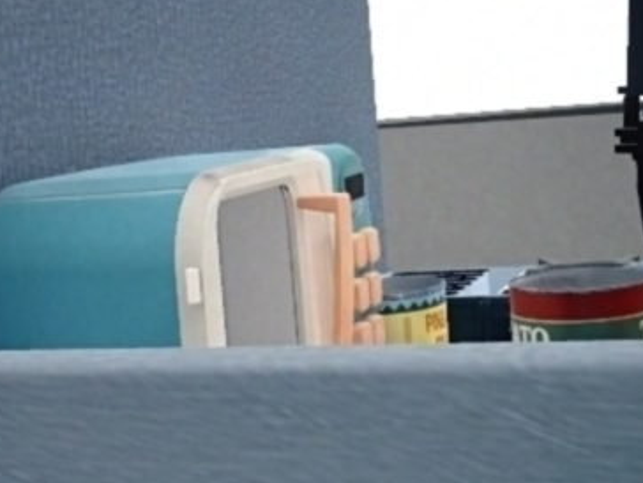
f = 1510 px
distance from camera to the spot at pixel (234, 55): 93.0 cm
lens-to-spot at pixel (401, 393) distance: 34.8 cm
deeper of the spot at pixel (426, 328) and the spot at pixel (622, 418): The spot at pixel (426, 328)
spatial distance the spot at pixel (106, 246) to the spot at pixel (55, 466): 19.8 cm
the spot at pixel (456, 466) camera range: 37.4 cm
